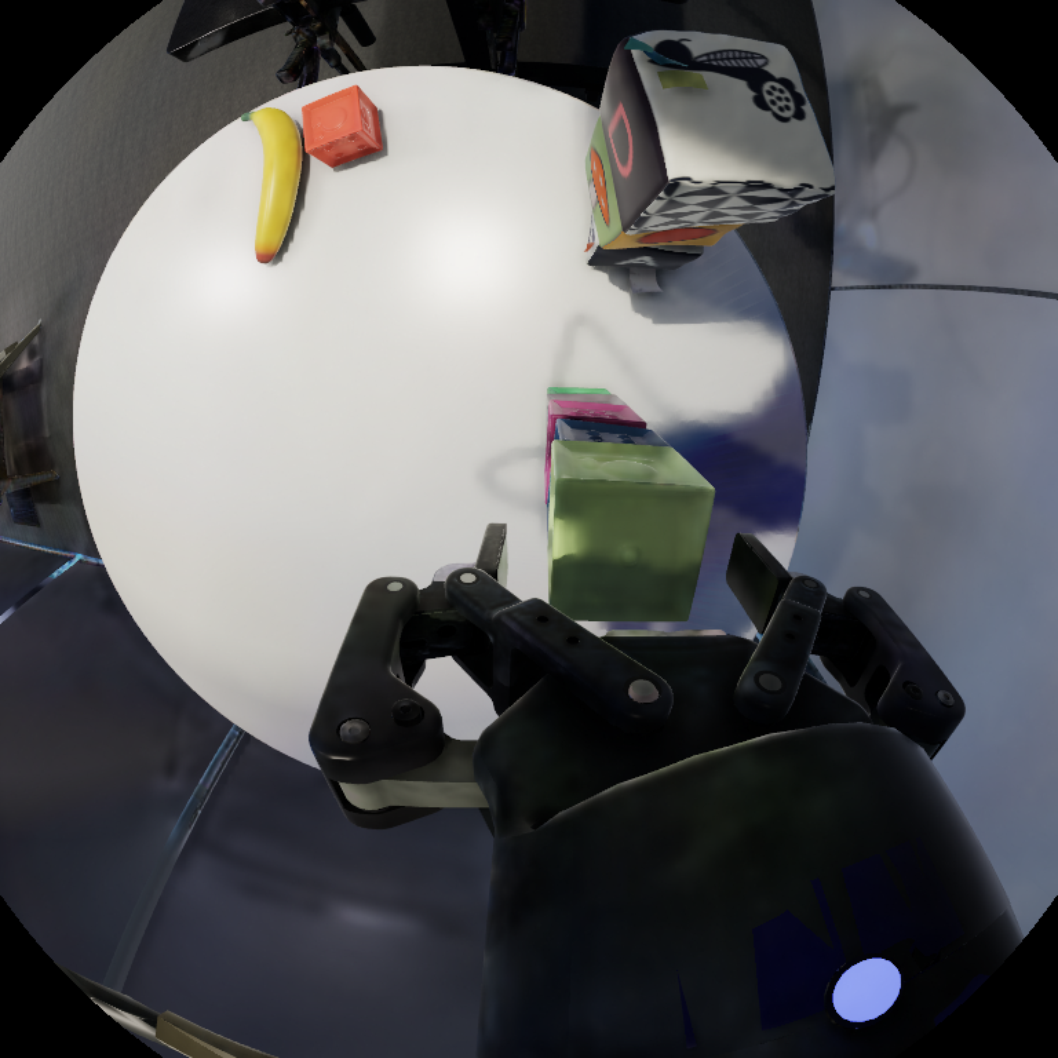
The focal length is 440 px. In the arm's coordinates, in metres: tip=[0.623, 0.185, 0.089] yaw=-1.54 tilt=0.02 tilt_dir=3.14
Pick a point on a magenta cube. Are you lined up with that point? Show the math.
Magenta cube: at (580, 412)
Where the gripper would land: (608, 511)
Offset right in the image ≈ -0.008 m
Offset up in the image ≈ 0.029 m
Image right, in the arm's axes = (cos(yaw), sin(yaw)) = (cos(-1.54), sin(-1.54)) = (0.031, -1.000)
Image up, in the arm's axes = (-sin(yaw), cos(yaw)) = (1.000, 0.031)
Move = offset right × image right + offset up × image up = -0.008 × (0.031, -1.000) + 0.029 × (1.000, 0.031) = (0.029, 0.009) m
Goal = tip + move = (0.623, 0.185) + (0.029, 0.009) = (0.652, 0.194) m
Length of the move = √(0.029² + 0.009²) = 0.030 m
Lined up (within 0.02 m)? 0.030 ≥ 0.02, so no
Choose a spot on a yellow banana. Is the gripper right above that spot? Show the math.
Yellow banana: at (277, 201)
Where the gripper would land: (608, 511)
Offset right in the image ≈ -0.273 m
Offset up in the image ≈ 0.214 m
Image right, in the arm's axes = (cos(yaw), sin(yaw)) = (cos(-1.54), sin(-1.54)) = (0.031, -1.000)
Image up, in the arm's axes = (-sin(yaw), cos(yaw)) = (1.000, 0.031)
Move = offset right × image right + offset up × image up = -0.273 × (0.031, -1.000) + 0.214 × (1.000, 0.031) = (0.206, 0.280) m
Goal = tip + move = (0.623, 0.185) + (0.206, 0.280) = (0.829, 0.465) m
Length of the move = √(0.206² + 0.280²) = 0.348 m
Lined up (within 0.02 m)? 0.348 ≥ 0.02, so no
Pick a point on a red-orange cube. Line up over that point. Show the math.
Red-orange cube: at (343, 115)
Where the gripper would land: (608, 511)
Offset right in the image ≈ -0.203 m
Offset up in the image ≈ 0.281 m
Image right, in the arm's axes = (cos(yaw), sin(yaw)) = (cos(-1.54), sin(-1.54)) = (0.031, -1.000)
Image up, in the arm's axes = (-sin(yaw), cos(yaw)) = (1.000, 0.031)
Move = offset right × image right + offset up × image up = -0.203 × (0.031, -1.000) + 0.281 × (1.000, 0.031) = (0.275, 0.212) m
Goal = tip + move = (0.623, 0.185) + (0.275, 0.212) = (0.898, 0.397) m
Length of the move = √(0.275² + 0.212²) = 0.347 m
Lined up already (within 0.02 m)? 0.347 ≥ 0.02, so no
